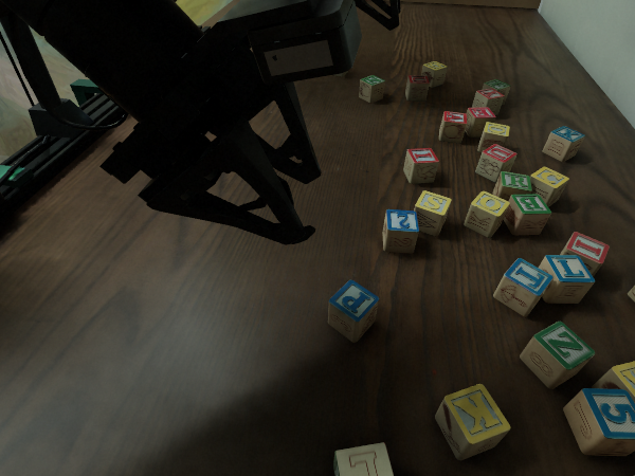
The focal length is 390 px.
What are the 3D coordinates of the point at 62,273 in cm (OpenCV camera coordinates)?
(-24.0, 3.1, 36.7)

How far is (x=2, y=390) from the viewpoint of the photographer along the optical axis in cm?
29.1

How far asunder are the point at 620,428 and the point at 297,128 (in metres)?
0.270

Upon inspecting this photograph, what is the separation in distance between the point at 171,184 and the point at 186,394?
17.6 centimetres

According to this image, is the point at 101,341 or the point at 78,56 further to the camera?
the point at 101,341

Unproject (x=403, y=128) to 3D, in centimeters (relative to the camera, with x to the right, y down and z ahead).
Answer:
(12.3, -16.2, 56.2)

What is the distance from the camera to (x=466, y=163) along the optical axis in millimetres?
502

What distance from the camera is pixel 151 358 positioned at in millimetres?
311

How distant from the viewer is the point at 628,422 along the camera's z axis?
0.842 feet

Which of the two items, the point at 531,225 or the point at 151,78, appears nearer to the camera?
the point at 151,78

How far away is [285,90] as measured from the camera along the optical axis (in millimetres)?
225

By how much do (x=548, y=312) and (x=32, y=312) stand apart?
1.451ft

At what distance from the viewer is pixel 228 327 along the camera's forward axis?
331mm

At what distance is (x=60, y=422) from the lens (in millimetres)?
277

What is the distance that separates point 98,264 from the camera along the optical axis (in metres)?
0.375

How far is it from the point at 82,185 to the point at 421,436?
0.442m

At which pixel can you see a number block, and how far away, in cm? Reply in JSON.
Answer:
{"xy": [397, 235], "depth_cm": 37.5}

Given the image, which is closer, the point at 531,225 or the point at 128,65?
the point at 128,65
